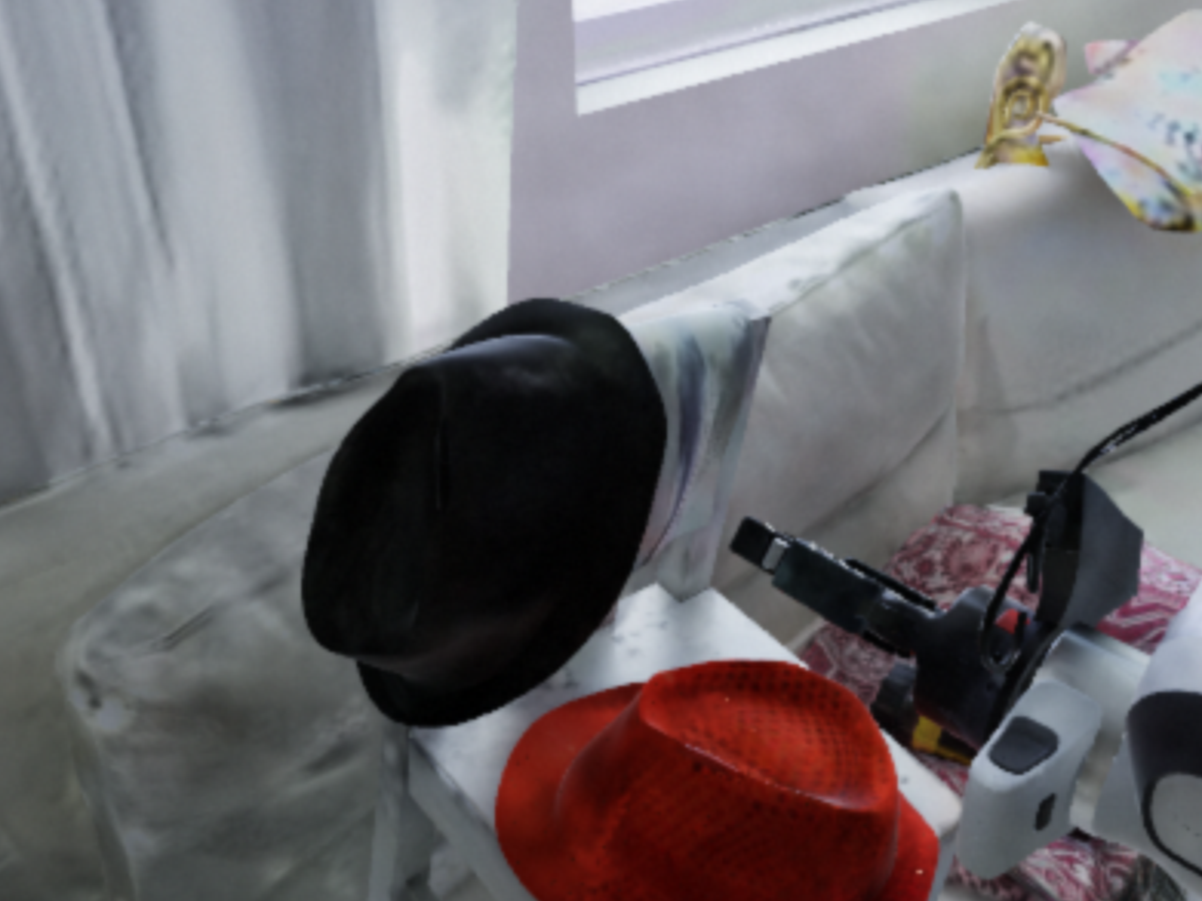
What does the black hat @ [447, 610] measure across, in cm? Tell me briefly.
Approximately 23.9 centimeters.
